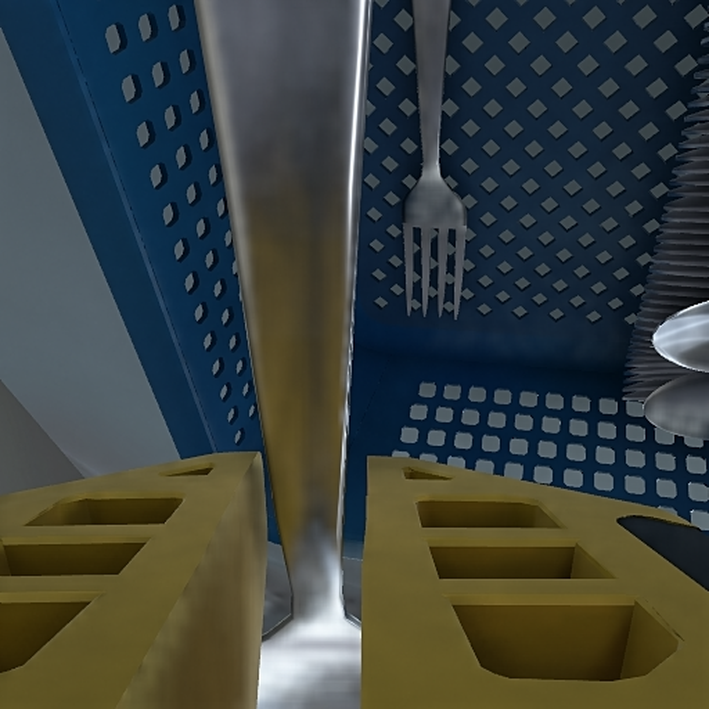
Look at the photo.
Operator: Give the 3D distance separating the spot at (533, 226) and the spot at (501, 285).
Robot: 3.3 cm
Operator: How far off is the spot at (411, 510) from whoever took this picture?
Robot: 6.2 cm
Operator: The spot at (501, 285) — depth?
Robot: 33.1 cm
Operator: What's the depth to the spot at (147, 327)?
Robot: 24.7 cm
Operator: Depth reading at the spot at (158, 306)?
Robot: 23.9 cm
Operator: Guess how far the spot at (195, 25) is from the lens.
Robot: 22.5 cm
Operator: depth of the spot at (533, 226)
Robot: 30.7 cm
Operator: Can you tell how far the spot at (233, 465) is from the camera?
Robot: 7.8 cm
